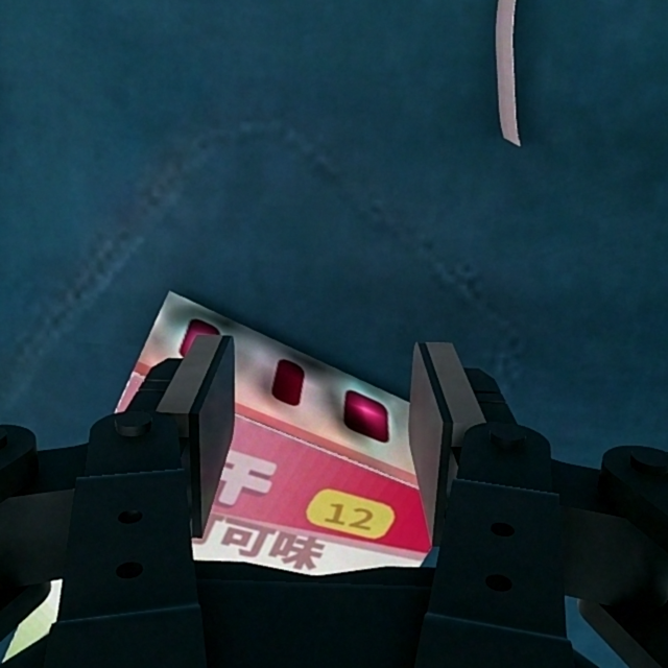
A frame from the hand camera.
Please tell me whether the spot at (99, 614) or the pink strip at (504, 33) is farther from the camera.
Answer: pink strip at (504, 33)
What's the distance between the spot at (621, 565) and the pink strip at (504, 33), in inches? Leave out the unit.
Answer: 6.2
Of the spot at (311, 456) and the spot at (528, 453), which sits deeper in the scene?
Answer: spot at (311, 456)
Depth reading at the spot at (413, 558), in inches? Leave out the unit.
Answer: 9.3
Find the distance between the spot at (540, 561) and the camera. Give it in inches. Leave out the unit.
Answer: 3.1
From the camera's viewpoint, is the spot at (532, 514) closer in than the spot at (621, 565)?
Answer: yes
